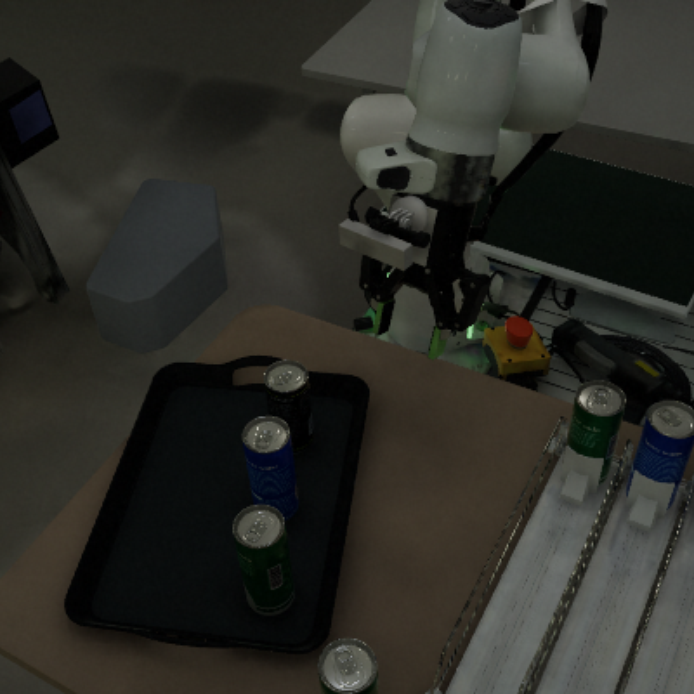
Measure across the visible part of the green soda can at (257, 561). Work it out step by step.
Physical size ≈ 5.1 cm
Edge pixels: (239, 564), (289, 556)
Size in the image = √((289 - 239)² + (564 - 556)²) = 51 px
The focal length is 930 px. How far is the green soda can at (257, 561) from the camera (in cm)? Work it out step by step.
Depth = focal length · physical size / size in the image = 930 · 5.1 / 51 = 93.0 cm
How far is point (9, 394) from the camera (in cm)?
257.1
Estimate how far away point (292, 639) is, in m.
0.965
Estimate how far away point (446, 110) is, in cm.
85.1
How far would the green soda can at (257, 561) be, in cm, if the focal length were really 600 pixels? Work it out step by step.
Depth = focal length · physical size / size in the image = 600 · 5.1 / 51 = 60.0 cm
